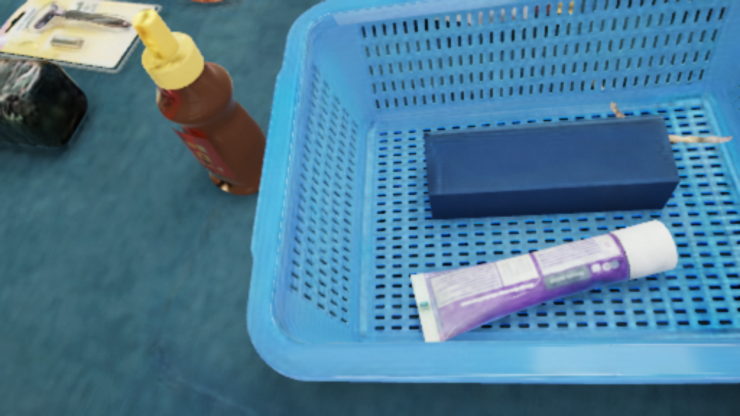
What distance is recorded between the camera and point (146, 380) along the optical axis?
14.66 inches

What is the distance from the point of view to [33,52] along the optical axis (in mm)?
581

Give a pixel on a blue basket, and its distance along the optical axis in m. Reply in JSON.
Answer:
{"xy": [338, 52], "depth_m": 0.396}

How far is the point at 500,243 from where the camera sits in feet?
1.23

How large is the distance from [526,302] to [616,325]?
0.06m

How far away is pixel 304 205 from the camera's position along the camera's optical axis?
1.066 feet

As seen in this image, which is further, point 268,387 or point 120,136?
point 120,136

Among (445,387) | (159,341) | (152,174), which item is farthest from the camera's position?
(152,174)

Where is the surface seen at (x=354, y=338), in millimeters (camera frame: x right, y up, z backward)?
(-10, -88, -351)

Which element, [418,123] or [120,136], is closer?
[418,123]

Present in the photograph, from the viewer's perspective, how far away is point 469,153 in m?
0.37

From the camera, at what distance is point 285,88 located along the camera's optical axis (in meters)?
0.34

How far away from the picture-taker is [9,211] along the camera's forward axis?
0.47m

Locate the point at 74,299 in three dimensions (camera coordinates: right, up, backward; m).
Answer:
(-0.235, -0.073, -0.416)

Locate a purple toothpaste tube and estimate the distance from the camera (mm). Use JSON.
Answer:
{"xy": [516, 282], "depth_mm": 331}

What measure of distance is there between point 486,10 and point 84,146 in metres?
0.39

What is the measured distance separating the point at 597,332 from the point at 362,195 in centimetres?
19.1

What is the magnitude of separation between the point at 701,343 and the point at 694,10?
0.24 meters

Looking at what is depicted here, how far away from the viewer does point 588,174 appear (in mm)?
345

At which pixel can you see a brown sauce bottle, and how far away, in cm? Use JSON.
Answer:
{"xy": [217, 110], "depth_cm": 35.8}
